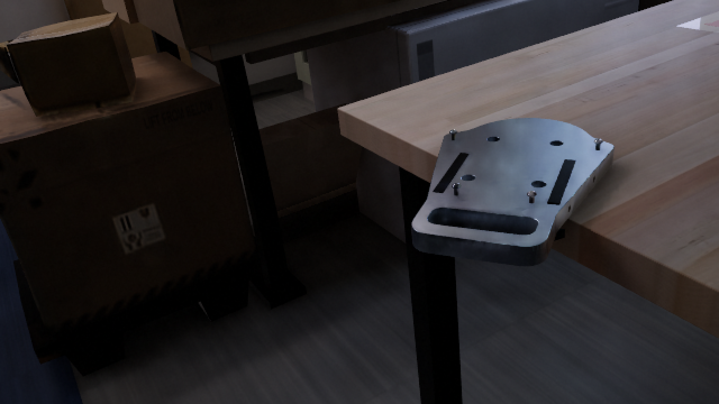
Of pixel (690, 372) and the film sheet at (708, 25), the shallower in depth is the film sheet at (708, 25).
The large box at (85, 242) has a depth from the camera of one hundred fifty-one centimetres.
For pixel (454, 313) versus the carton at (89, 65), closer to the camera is pixel (454, 313).
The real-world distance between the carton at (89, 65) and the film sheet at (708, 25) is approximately one hundred twenty-three centimetres.
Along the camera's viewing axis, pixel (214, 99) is one hundred fifty-four centimetres out.
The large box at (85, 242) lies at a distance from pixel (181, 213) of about twenty-two centimetres.
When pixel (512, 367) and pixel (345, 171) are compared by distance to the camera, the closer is pixel (512, 367).
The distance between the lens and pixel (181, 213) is one hundred sixty centimetres.
